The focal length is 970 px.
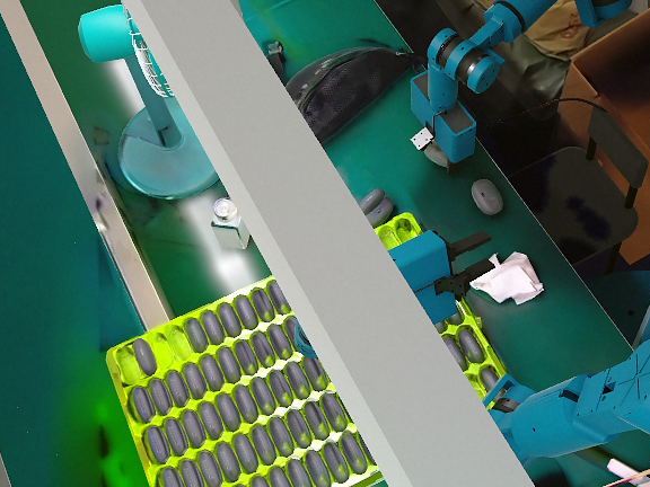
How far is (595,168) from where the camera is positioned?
6.902ft

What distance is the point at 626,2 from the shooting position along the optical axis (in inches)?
63.01

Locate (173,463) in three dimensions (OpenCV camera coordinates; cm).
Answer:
(-24.2, 35.2, 154.5)

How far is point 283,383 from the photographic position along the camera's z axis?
158.0 cm

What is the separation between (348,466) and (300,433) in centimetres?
9.0

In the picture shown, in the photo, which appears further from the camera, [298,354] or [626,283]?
[626,283]

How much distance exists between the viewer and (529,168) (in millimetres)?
2122

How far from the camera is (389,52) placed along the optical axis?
185.2cm

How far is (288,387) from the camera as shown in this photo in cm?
158.3

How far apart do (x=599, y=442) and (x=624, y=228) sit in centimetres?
100.1

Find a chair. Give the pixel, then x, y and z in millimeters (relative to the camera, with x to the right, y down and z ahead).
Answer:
(568, 217), at (512, -56, 2057)

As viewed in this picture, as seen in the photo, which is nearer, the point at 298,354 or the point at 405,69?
the point at 298,354

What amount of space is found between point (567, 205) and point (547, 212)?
44mm

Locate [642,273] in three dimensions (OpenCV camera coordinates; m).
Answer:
(0.693, 0.065, 2.132)

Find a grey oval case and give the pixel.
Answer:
(322, 434)

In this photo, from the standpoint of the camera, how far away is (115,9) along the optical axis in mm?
1543

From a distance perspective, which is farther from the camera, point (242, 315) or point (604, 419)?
point (242, 315)

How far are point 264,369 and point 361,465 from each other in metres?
0.231

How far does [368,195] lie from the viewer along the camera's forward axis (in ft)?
5.626
